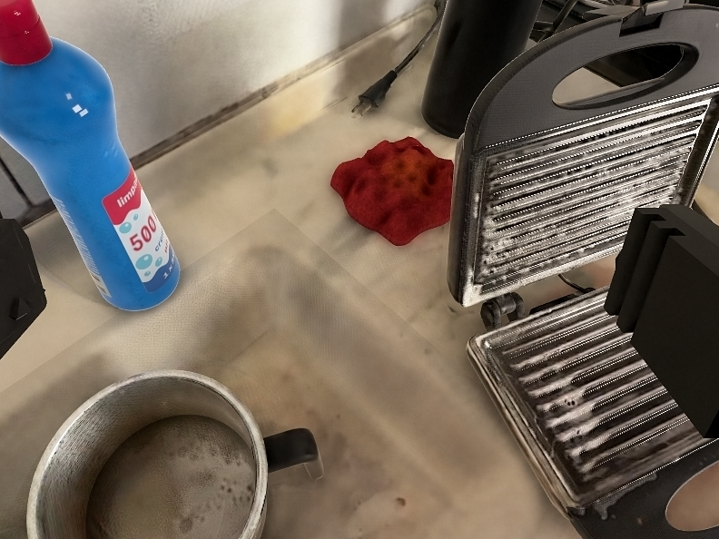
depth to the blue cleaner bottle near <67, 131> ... 262 mm
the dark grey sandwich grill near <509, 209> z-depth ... 352 mm
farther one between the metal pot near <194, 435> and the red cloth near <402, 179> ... The red cloth
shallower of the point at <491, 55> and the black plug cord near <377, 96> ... The point at <491, 55>
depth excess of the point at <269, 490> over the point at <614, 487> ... 108 mm
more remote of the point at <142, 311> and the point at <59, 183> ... The point at <142, 311>
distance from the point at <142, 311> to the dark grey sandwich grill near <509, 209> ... 306 mm
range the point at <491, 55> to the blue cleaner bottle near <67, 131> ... 383 mm
